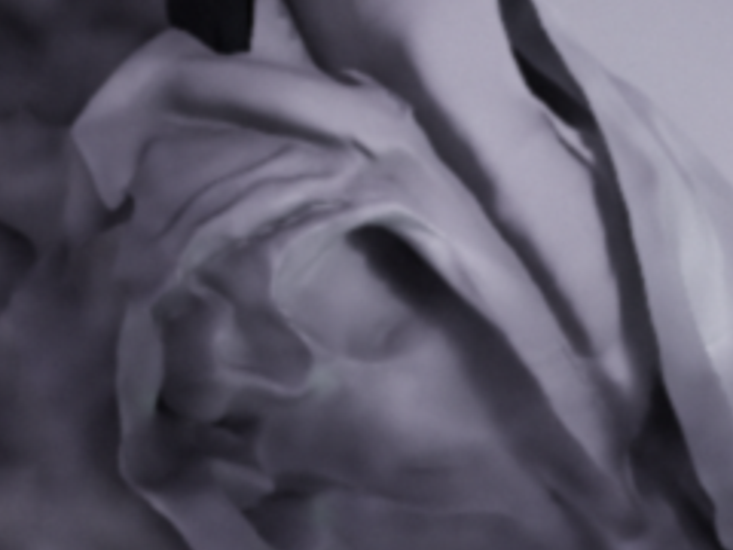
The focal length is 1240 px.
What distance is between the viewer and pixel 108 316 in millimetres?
232

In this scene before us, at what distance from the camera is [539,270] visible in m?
0.228

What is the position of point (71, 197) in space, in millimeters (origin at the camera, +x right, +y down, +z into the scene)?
(-57, -16, 249)

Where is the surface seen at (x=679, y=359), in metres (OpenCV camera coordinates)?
(0.055, 0.014, 0.213)

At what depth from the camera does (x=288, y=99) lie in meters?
0.236

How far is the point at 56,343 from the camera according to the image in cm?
23.5

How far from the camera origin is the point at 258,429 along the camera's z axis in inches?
9.38

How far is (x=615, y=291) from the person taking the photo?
0.732 feet

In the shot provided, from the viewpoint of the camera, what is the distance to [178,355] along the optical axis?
0.224 m

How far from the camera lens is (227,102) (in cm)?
24.2

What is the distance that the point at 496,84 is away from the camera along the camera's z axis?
23.1 cm
